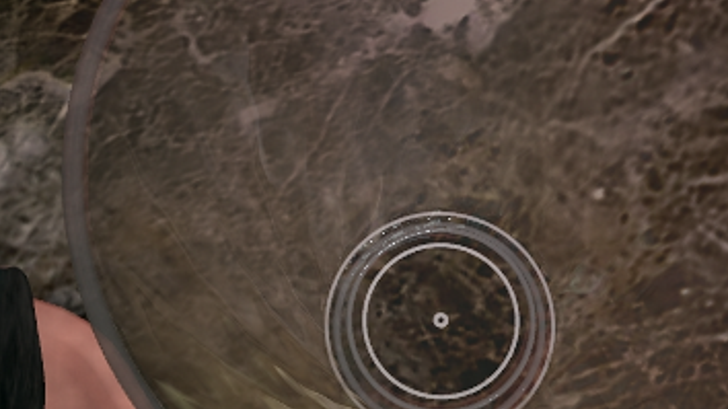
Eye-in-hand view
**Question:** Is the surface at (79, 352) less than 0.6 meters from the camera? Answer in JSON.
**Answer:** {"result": true}

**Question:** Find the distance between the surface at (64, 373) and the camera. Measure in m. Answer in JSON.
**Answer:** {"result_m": 0.239}

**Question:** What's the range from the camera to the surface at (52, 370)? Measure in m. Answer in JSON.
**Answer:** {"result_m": 0.240}

